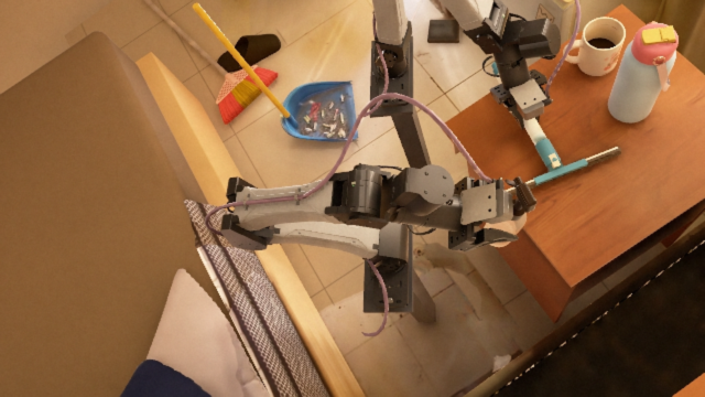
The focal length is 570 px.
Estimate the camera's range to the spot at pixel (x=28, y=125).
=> 171 cm
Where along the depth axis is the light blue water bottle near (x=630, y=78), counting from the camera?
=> 104 cm
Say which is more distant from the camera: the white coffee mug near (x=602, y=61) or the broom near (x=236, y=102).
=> the broom
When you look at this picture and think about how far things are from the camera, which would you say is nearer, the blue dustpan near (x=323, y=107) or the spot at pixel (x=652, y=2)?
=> the spot at pixel (x=652, y=2)
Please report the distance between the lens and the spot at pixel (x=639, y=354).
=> 162 cm
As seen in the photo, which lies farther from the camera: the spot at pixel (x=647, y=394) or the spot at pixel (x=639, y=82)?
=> the spot at pixel (x=647, y=394)
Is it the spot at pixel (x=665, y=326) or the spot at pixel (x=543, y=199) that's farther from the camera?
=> the spot at pixel (x=665, y=326)
